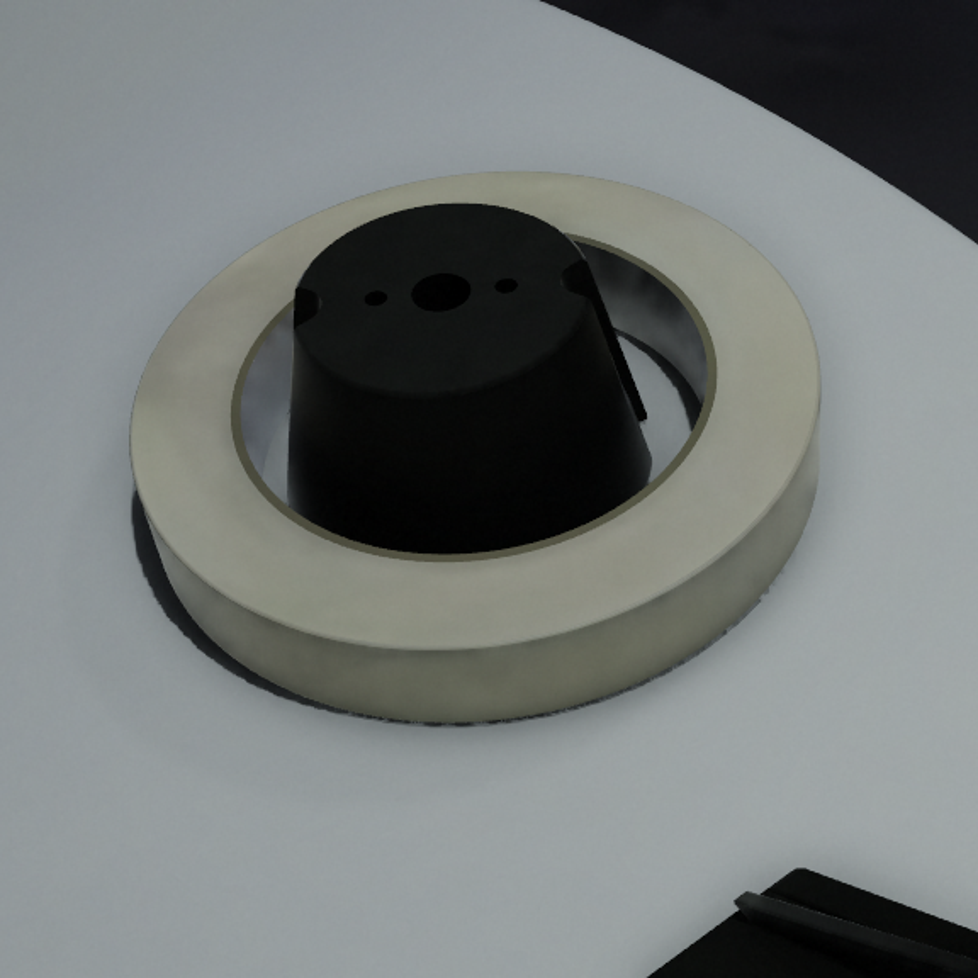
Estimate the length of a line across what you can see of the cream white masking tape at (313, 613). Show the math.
Real size ≈ 11.1 cm
Edges: (129, 447), (820, 447)
Size in pixels = 820 - 129 = 691 px
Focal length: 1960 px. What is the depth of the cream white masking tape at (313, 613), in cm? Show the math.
Distance = focal length · real size / size in pixels = 1960 · 11.1 / 691 = 31.5 cm
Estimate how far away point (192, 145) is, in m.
0.41
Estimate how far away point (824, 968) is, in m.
0.24
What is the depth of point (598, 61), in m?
0.41
